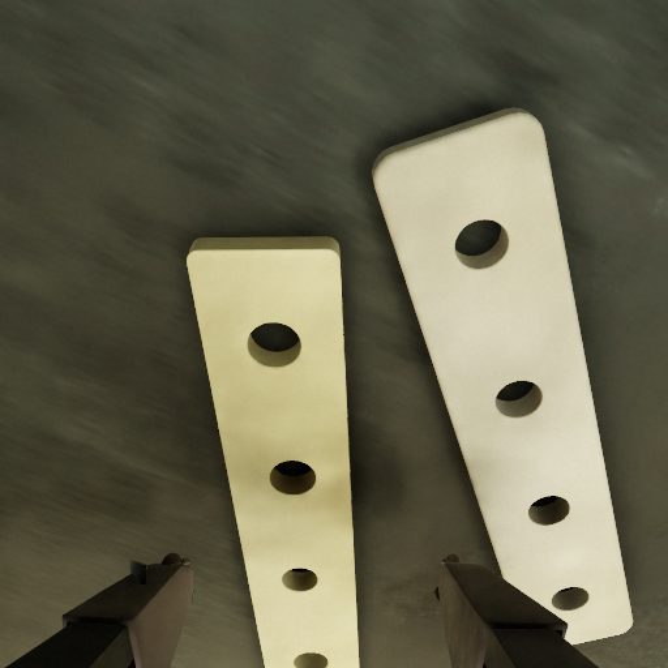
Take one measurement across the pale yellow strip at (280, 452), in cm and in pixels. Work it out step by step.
Physical size ~ 2.8 cm
Endpoints: (224, 455), (349, 449)
Apparent size = sqrt((349 - 224)**2 + (455 - 449)**2) = 125 px
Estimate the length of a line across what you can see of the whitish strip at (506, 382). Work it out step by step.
Physical size ~ 3.0 cm
Endpoints: (443, 395), (587, 367)
Apparent size = sqrt((587 - 443)**2 + (395 - 367)**2) = 147 px
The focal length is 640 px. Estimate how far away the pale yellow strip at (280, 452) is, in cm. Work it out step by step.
Depth = focal length * physical size / apparent size = 640 * 2.8 / 125 = 14.3 cm
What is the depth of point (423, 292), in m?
0.12
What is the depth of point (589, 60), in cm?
10.8
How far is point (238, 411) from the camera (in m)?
0.14
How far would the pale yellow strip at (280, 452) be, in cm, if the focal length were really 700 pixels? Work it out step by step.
Depth = focal length * physical size / apparent size = 700 * 2.8 / 125 = 15.7 cm
